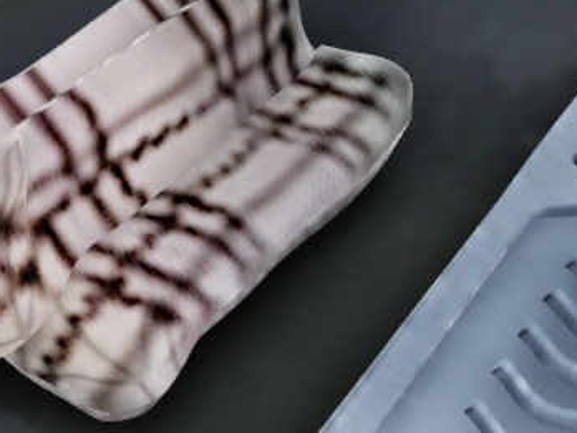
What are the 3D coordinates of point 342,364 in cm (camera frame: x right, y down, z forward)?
(1.2, 3.3, 19.8)

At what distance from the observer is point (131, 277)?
18.2cm

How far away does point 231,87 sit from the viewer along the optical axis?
0.683 ft

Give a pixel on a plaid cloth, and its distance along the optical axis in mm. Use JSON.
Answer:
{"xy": [151, 125], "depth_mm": 193}

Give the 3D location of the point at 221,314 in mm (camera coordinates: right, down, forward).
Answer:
(-15, 22, 195)

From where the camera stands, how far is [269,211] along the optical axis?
19.7cm

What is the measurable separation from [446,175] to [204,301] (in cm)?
8.3

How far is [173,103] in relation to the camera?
0.196m

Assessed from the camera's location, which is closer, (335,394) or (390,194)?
(335,394)

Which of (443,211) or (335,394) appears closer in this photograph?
(335,394)

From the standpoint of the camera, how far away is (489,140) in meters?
0.245

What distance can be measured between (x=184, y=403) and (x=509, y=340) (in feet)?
0.246

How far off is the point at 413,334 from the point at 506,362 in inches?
0.79

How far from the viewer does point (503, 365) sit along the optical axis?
7.75 inches

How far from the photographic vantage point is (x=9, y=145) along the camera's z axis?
16.7 cm

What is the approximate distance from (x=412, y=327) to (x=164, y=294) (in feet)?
0.183

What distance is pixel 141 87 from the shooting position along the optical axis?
189 millimetres
